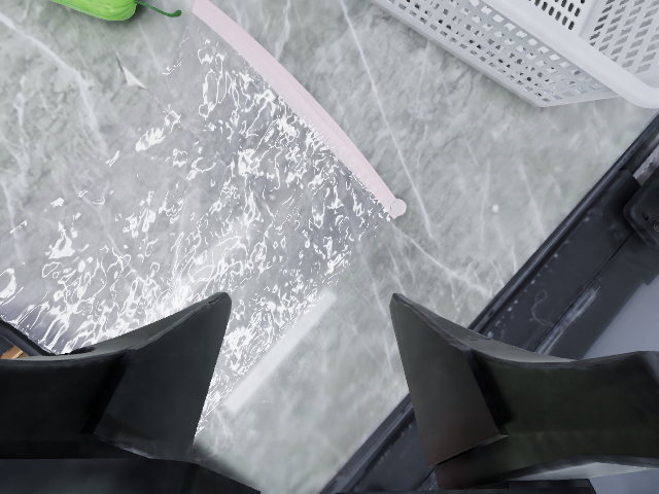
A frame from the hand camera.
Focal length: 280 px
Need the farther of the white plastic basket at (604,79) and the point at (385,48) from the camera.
the point at (385,48)
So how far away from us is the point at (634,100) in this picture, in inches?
8.5 in
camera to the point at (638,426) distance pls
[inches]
1.5 in
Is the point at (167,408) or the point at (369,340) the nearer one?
the point at (167,408)
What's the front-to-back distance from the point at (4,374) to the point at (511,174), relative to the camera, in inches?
10.7 in
